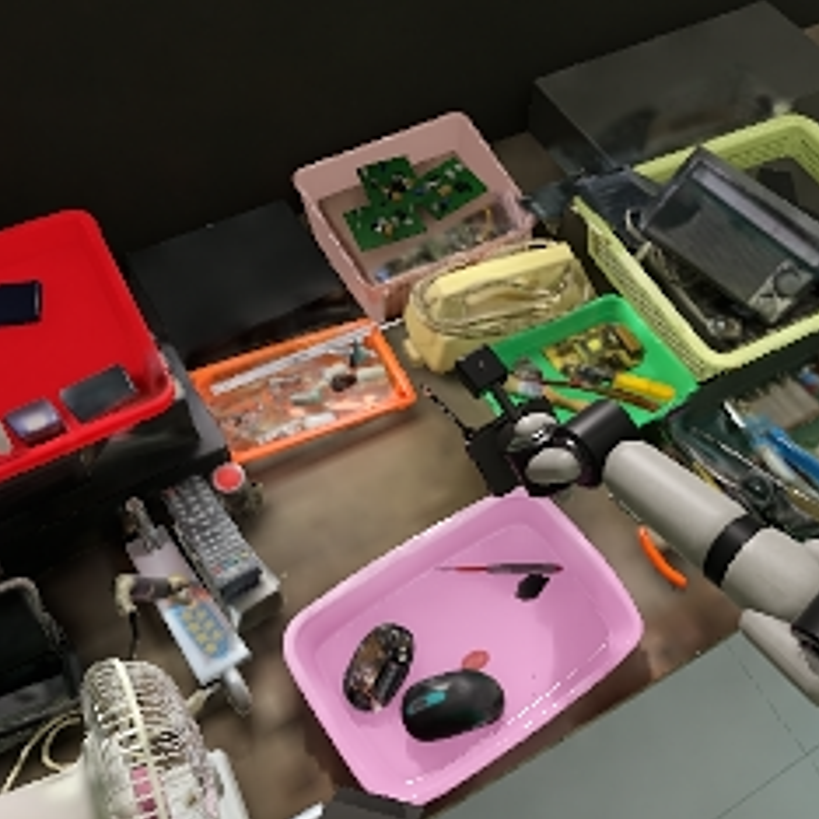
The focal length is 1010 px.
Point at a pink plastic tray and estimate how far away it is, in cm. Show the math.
Location: (544, 652)
Endpoints: (328, 731), (598, 551)
Size in pixels = √((598 − 328)² + (731 − 551)²) = 324 px
Real size ≈ 31.4 cm
Depth = focal length × real size / size in pixels = 1010 × 31.4 / 324 = 97.9 cm
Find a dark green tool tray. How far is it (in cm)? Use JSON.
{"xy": [789, 404], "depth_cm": 119.8}
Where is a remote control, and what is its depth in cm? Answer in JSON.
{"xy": [222, 544], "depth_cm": 96.7}
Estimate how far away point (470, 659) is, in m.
0.994
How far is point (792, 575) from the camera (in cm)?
74.9
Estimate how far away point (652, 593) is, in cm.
105.5
